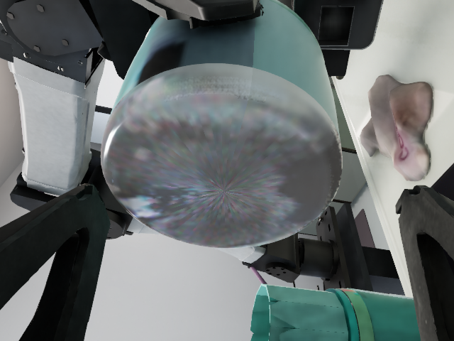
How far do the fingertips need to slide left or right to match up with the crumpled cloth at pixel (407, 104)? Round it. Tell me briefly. That's 22 cm right.
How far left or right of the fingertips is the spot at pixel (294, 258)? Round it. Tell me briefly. Close to 6 cm right.
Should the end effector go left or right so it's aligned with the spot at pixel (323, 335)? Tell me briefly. right
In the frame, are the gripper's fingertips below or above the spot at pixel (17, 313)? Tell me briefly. In the frame, the gripper's fingertips are above the spot at pixel (17, 313).
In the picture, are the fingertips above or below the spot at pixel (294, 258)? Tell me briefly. In the picture, the fingertips are above the spot at pixel (294, 258).
